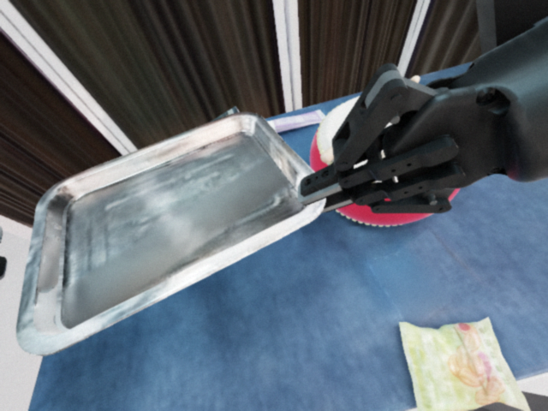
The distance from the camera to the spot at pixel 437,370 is 26.4 cm.
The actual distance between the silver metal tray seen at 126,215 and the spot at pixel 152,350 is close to 23.3 cm.
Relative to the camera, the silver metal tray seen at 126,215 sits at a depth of 22.9 cm.
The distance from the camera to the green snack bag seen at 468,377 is 25.3 cm.
